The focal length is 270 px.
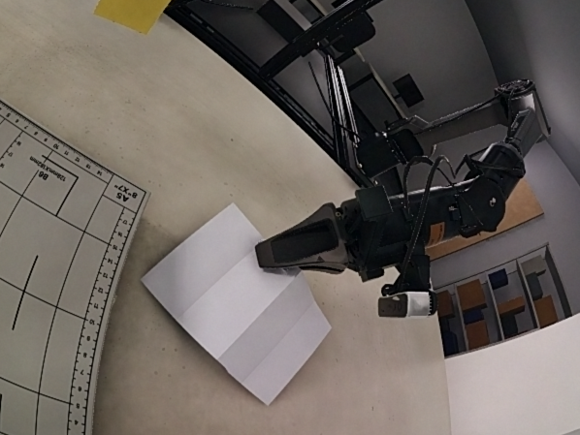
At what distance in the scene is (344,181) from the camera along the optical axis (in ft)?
1.930

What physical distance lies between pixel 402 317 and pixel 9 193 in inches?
11.54

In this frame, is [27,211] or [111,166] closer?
[27,211]

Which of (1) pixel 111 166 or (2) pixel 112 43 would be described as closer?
(1) pixel 111 166

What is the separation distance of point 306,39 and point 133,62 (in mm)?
320

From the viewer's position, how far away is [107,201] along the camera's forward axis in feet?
0.518

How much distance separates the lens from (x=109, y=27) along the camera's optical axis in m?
0.244

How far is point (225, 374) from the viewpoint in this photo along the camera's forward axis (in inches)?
8.03

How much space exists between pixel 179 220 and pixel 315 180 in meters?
0.290

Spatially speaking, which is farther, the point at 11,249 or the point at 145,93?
the point at 145,93

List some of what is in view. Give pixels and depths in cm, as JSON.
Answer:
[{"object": "white paper", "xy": [261, 304], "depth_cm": 21.1}]

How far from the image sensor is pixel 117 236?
0.156 m

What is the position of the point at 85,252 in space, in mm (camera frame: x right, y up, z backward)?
(-125, -19, -135)

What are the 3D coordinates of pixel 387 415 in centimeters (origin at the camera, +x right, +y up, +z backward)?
(15.6, -32.2, -34.6)

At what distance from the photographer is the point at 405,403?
0.404 metres

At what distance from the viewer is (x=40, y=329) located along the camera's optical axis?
95mm

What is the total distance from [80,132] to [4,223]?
4.78 inches

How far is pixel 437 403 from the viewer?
20.71 inches
